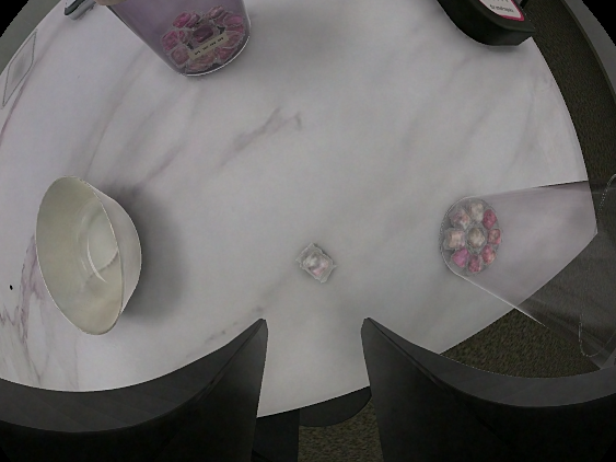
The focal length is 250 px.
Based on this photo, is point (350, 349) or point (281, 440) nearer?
point (350, 349)

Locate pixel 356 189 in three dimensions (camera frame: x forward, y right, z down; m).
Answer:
(0.174, 0.034, -0.029)

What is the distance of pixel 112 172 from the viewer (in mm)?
172

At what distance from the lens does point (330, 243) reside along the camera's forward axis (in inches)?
6.98

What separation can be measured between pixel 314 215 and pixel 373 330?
0.10 metres

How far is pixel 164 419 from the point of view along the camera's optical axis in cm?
2.6

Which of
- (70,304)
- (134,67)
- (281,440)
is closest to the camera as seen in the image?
(70,304)

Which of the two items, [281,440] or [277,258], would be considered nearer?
[277,258]

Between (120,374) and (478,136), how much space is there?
418 millimetres

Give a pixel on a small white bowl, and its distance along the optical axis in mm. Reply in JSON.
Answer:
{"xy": [93, 252], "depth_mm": 175}

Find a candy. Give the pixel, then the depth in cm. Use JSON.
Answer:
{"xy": [315, 264], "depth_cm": 17.0}

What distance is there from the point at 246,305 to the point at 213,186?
9.2cm

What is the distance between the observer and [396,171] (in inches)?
6.83

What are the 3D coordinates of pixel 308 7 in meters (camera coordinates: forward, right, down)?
(0.162, 0.001, -0.197)

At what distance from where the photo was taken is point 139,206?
17.4 cm

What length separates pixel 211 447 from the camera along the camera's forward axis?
0.04 metres

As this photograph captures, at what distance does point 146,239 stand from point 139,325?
0.268 ft

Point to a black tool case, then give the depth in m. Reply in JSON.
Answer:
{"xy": [477, 16], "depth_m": 0.131}

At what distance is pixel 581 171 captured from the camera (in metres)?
0.17

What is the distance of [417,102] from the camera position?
0.17 meters
